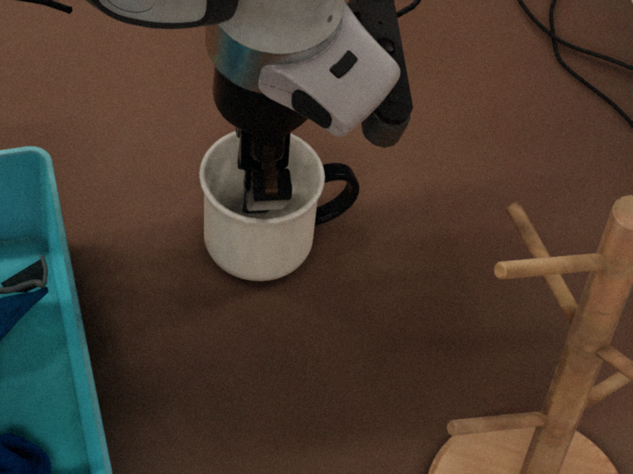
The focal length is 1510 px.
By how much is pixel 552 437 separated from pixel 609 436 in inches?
6.32

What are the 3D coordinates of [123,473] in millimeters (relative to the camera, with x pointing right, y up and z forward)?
(-139, -170, 1085)

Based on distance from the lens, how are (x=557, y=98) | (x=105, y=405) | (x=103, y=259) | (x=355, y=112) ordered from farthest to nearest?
(x=557, y=98)
(x=103, y=259)
(x=105, y=405)
(x=355, y=112)

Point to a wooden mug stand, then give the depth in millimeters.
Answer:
(518,453), 1102 millimeters

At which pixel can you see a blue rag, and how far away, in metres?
[21, 301], 1.109 metres

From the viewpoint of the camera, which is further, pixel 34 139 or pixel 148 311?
pixel 34 139

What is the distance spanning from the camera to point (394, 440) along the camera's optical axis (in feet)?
3.664

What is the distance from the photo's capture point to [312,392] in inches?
44.77

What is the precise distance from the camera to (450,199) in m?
1.260

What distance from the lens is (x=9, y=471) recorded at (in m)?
1.050

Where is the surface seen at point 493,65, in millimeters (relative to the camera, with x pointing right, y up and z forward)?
(160, 155, 1359)

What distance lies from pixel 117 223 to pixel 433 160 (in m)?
0.275

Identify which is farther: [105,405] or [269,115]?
[105,405]

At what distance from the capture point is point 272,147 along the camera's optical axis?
41.90 inches

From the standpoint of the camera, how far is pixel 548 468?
3.331 ft

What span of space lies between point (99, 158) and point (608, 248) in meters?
0.552

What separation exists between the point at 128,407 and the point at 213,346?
0.271 ft

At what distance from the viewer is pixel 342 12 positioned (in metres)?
0.969

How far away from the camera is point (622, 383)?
0.982 m
